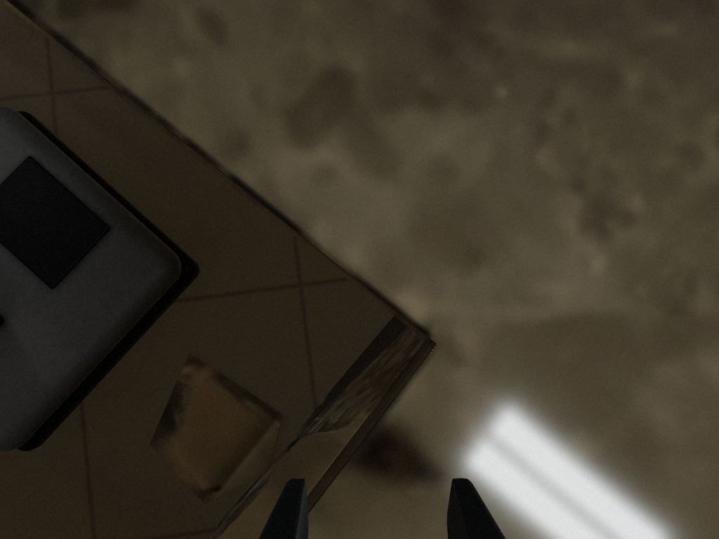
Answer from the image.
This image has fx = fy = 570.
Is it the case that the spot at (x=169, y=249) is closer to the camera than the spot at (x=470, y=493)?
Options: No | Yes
No

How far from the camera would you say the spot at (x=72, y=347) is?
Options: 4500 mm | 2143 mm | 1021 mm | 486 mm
1021 mm

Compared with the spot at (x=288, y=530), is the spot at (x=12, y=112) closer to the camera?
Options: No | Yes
No

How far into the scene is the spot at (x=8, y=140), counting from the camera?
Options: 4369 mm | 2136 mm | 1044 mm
1044 mm

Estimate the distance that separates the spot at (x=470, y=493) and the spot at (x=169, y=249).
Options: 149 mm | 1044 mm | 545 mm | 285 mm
1044 mm

